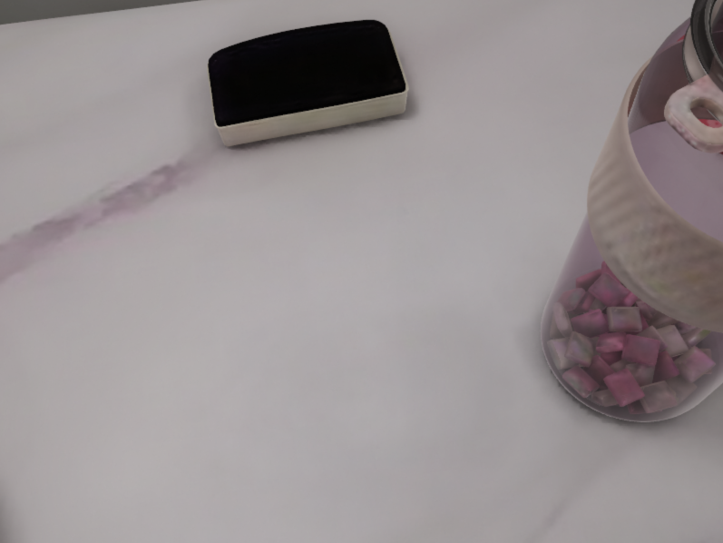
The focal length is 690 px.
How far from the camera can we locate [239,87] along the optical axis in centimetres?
40.1

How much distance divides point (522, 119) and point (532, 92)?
0.02 meters

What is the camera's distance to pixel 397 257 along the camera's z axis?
365 mm

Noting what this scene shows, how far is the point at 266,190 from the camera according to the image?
1.284ft

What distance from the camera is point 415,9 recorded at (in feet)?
1.52

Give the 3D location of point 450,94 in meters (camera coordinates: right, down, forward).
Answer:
(0.054, -0.107, 0.423)

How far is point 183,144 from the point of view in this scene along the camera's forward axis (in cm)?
41.1

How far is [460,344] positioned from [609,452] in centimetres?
8.2

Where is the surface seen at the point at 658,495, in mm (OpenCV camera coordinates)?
(128, 96, 299)

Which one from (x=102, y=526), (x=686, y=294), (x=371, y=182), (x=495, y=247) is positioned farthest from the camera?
(x=371, y=182)

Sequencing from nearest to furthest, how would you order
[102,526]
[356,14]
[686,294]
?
[686,294], [102,526], [356,14]

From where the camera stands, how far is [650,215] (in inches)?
8.01

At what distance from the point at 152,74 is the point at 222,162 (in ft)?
0.30

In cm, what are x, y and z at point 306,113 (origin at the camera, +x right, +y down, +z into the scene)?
(-3.2, -9.0, 39.5)

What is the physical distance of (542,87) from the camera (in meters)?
0.42

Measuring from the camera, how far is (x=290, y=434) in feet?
1.04

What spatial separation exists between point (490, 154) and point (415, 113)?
5.3cm

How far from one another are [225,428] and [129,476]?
0.160ft

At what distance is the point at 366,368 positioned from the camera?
33.4cm

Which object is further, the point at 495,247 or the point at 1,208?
the point at 1,208

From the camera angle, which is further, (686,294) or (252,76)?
(252,76)

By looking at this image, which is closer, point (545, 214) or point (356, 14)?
point (545, 214)

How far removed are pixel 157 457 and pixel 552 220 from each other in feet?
0.77
